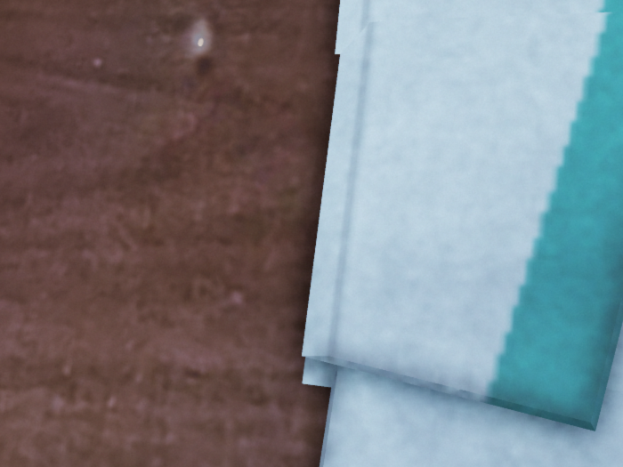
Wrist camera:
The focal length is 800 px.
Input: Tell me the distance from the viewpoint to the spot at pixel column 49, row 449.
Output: 169 mm
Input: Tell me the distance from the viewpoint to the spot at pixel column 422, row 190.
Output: 153 mm
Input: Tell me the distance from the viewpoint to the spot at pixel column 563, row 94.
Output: 151 mm
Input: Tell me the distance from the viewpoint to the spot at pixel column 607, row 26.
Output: 152 mm
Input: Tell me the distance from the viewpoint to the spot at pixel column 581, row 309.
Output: 141 mm
